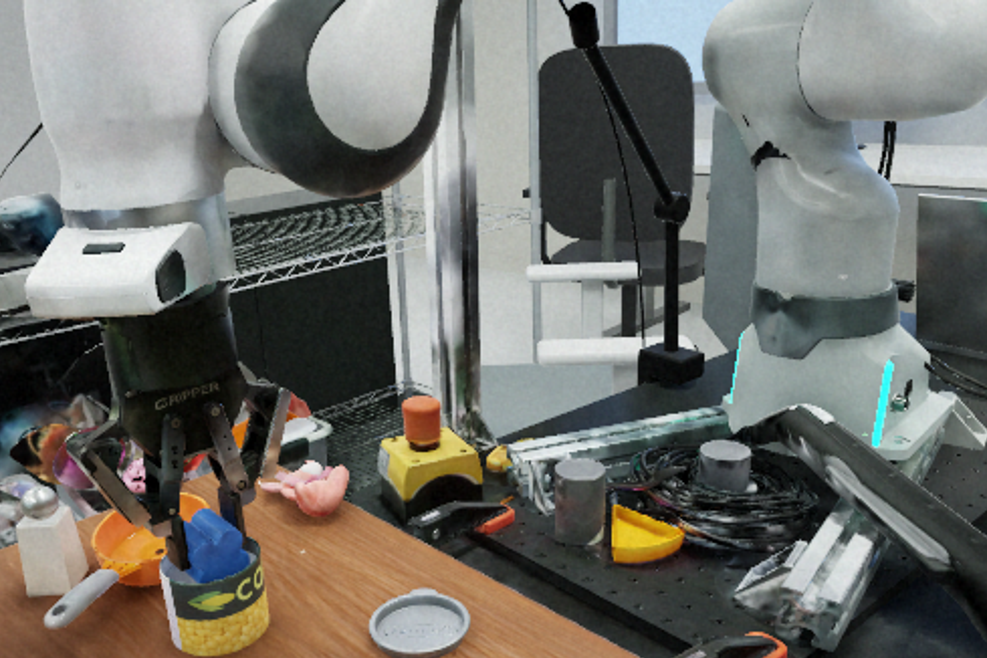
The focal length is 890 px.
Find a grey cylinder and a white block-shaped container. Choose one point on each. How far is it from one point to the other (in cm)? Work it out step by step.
Grey cylinder: at (570, 505), depth ~ 73.5 cm
White block-shaped container: at (43, 535), depth ~ 63.6 cm
Difference in the image plane ~ 39.1 cm
Depth difference = 73.5 - 63.6 = 9.9 cm
Total distance = sqrt(difference in the image plane**2 + depth difference**2) = sqrt(39.1**2 + 9.9**2) = 40.3 cm
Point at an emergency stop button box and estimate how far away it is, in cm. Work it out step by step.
Location: (428, 467)
Edges: (379, 467), (468, 444)
Size in pixels = sqrt((468 - 379)**2 + (467 - 444)**2) = 92 px
Actual size ~ 8.9 cm
Depth = focal length * actual size / size in pixels = 890 * 8.9 / 92 = 86.1 cm
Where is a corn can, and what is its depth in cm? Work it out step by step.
Location: (206, 630)
Edges: (167, 609), (266, 590)
Size in pixels = sqrt((266 - 167)**2 + (609 - 590)**2) = 101 px
Actual size ~ 6.2 cm
Depth = focal length * actual size / size in pixels = 890 * 6.2 / 101 = 54.6 cm
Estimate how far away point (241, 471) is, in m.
0.56
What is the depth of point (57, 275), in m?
0.43
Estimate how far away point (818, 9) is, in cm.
66.5
